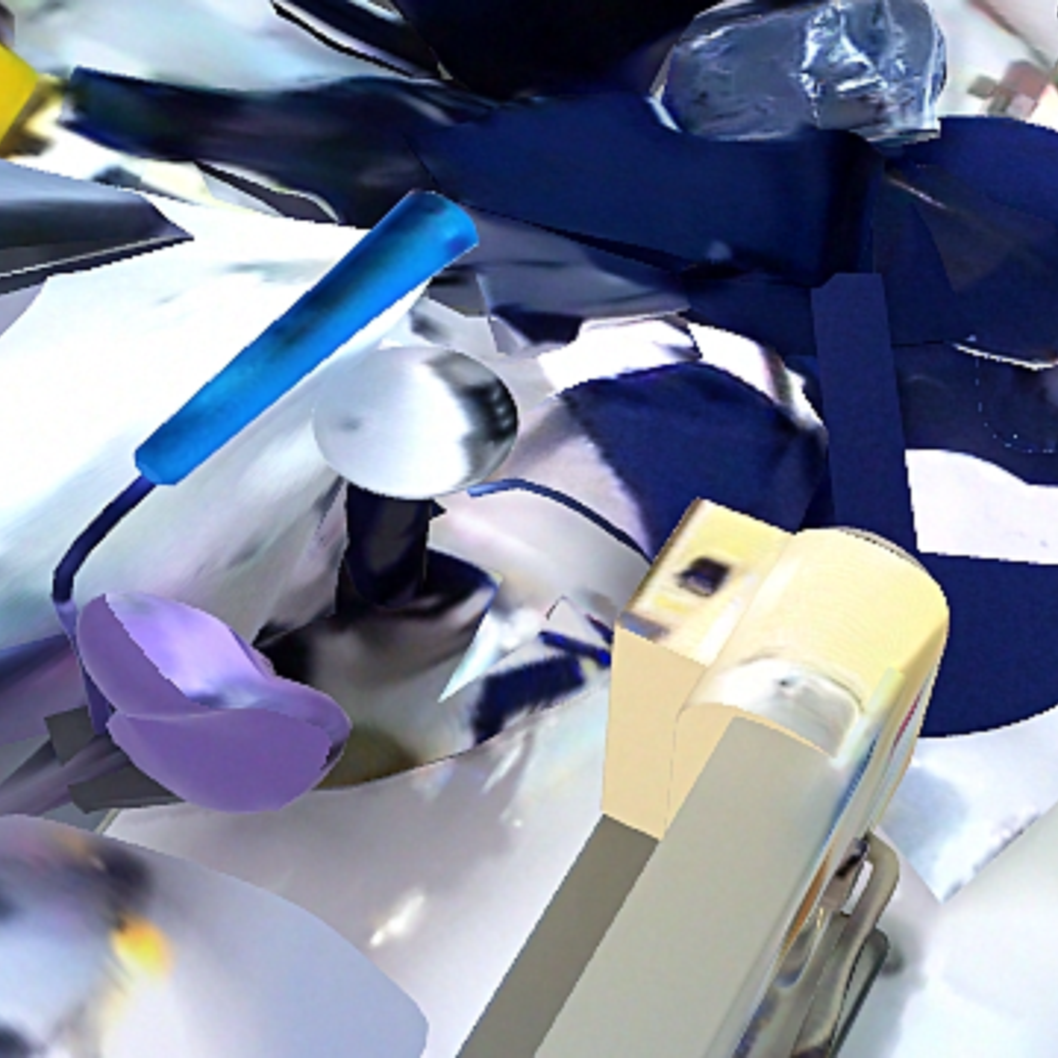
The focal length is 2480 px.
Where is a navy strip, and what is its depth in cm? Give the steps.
Location: (862, 351)
Edge pixels: (826, 424), (898, 414)
Apparent size = sqrt((898 - 826)^2 + (424 - 414)^2) = 73 px
Real size ≈ 4.9 cm
Depth = focal length * real size / apparent size = 2480 * 4.9 / 73 = 166.5 cm
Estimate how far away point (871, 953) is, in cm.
141.3
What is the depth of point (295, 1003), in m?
1.277
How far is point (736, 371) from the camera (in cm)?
160.8
